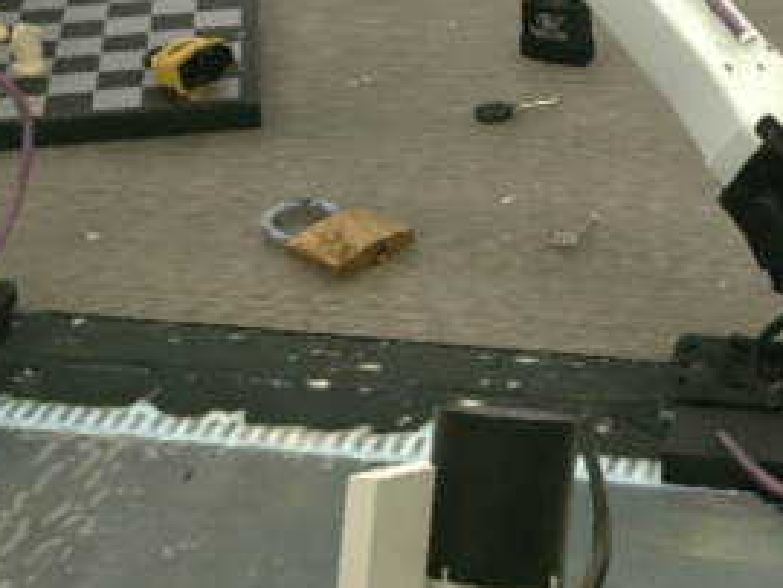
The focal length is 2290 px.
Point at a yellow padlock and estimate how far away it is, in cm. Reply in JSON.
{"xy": [207, 62], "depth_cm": 167.9}
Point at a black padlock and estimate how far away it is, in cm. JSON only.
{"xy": [555, 36], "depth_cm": 173.8}
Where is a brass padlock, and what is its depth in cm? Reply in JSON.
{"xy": [329, 244], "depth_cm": 146.3}
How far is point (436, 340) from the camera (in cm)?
137.8
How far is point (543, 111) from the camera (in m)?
1.672
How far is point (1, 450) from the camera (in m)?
1.288
